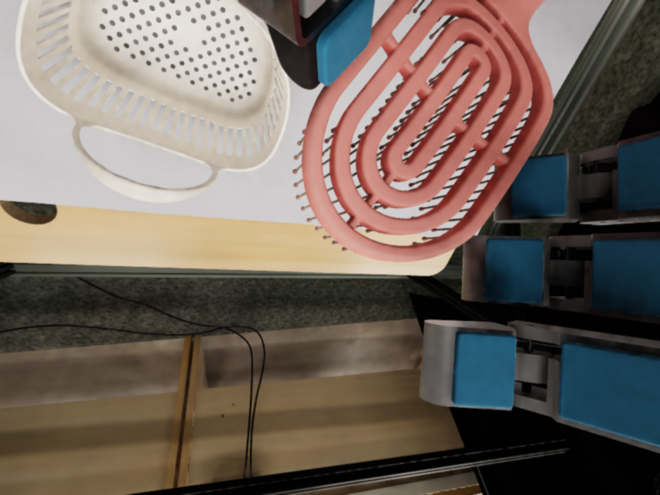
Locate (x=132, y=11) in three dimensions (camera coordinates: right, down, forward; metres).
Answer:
(-0.154, -0.185, 0.298)

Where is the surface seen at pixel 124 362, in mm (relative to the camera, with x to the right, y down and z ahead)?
(-889, 499, 1650)

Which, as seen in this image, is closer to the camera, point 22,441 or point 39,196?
point 39,196

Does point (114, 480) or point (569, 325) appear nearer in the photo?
point (114, 480)

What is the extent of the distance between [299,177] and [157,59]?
0.561 feet

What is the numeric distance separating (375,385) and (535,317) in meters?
0.755

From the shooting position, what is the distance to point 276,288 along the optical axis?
4.984ft

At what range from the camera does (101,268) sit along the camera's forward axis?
1252mm

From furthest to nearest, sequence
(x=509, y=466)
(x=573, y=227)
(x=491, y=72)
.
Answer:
(x=573, y=227)
(x=509, y=466)
(x=491, y=72)

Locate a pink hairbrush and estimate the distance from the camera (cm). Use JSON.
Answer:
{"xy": [486, 21], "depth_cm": 14.4}

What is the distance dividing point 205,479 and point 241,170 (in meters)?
1.285

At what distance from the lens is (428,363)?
116 mm

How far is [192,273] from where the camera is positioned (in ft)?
4.407

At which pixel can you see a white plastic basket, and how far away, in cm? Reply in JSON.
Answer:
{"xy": [235, 112], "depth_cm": 35.9}

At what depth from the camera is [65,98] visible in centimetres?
25.2

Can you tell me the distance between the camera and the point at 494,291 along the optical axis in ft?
0.421

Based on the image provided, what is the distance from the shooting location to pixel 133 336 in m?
1.555

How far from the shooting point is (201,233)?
477mm

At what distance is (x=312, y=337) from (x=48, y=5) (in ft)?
5.424
